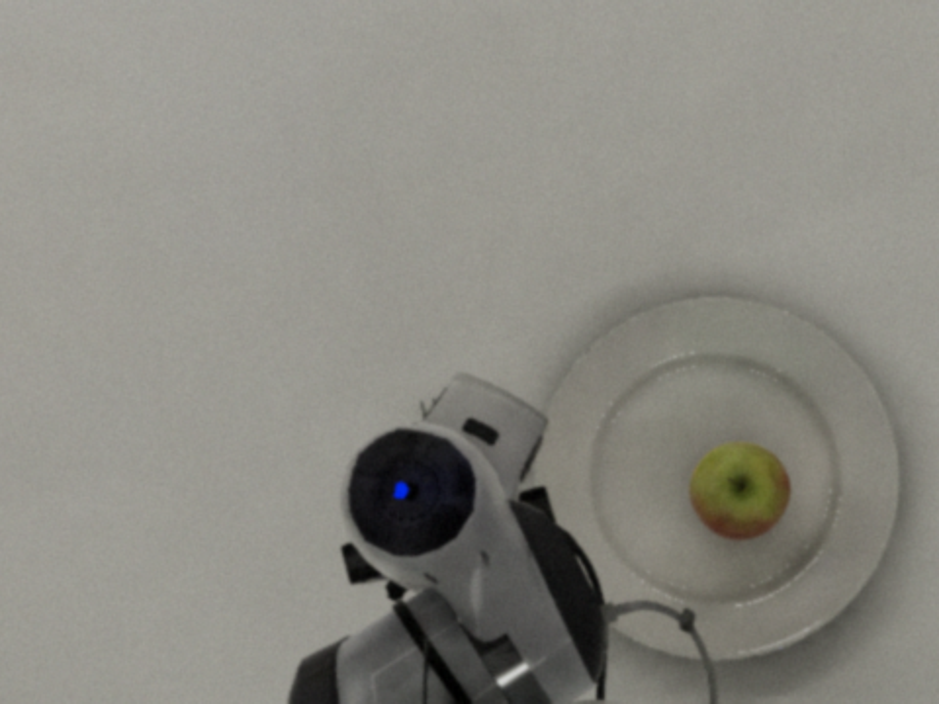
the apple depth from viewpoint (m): 1.66
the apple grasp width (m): 0.07
